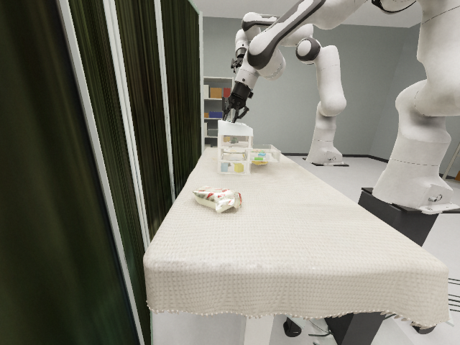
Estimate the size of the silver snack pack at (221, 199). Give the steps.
Real size ≈ 14.5 cm
Endpoints: (194, 196), (242, 203)
Apparent size = √((242 − 194)² + (203 − 196)²) = 49 px
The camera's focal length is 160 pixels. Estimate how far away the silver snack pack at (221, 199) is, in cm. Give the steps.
Distance = focal length × real size ÷ apparent size = 160 × 14.5 ÷ 49 = 47.3 cm
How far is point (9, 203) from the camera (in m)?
0.19
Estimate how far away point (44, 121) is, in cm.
21.6
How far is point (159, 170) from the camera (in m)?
1.13
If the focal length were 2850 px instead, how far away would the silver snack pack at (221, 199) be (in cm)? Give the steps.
Distance = focal length × real size ÷ apparent size = 2850 × 14.5 ÷ 49 = 843.4 cm
